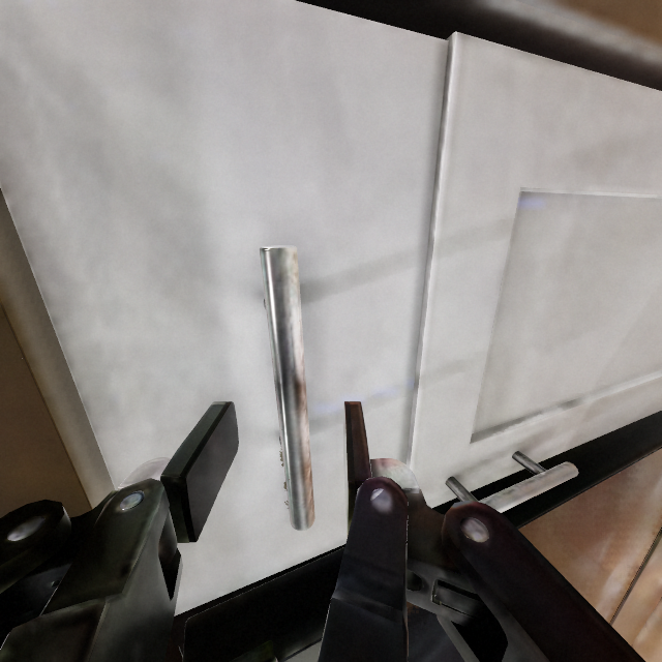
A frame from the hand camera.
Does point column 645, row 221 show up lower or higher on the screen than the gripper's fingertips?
higher
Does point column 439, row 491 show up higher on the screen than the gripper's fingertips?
no
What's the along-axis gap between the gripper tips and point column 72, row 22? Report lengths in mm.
12 mm
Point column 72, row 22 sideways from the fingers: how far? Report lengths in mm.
58 mm left
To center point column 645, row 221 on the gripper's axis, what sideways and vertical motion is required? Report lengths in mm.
268 mm right; 80 mm up
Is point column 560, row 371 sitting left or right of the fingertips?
right
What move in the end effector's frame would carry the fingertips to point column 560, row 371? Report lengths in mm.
220 mm right; 45 mm down; 126 mm forward
